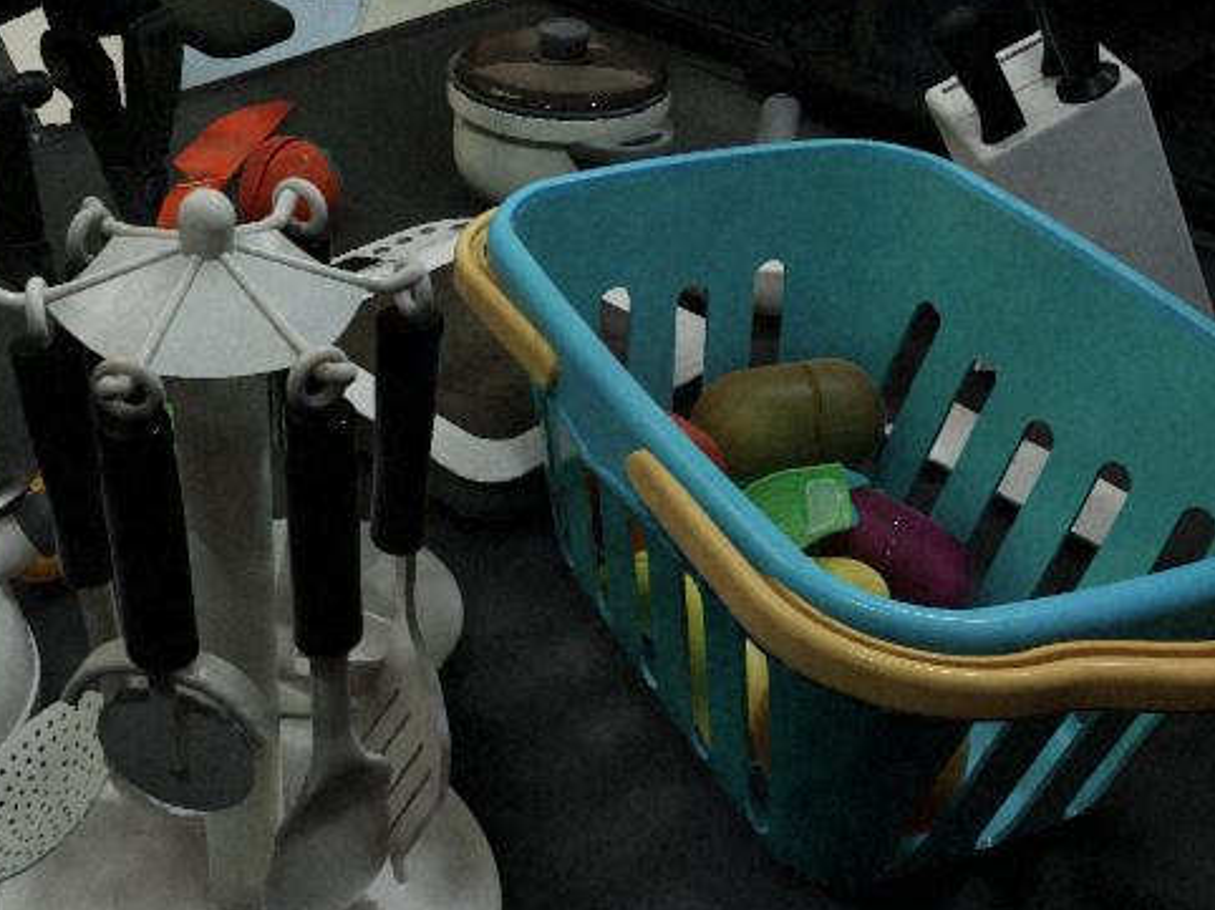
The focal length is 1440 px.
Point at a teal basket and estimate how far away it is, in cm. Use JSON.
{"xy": [528, 270], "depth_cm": 42.1}
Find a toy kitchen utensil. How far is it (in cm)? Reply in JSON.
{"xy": [152, 717], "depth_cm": 30.6}
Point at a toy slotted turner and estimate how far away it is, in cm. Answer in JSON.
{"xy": [404, 732], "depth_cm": 37.5}
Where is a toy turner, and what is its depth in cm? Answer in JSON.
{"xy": [344, 812], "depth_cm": 33.3}
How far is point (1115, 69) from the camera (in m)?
0.550
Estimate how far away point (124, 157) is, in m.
0.526
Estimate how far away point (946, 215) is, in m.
0.491
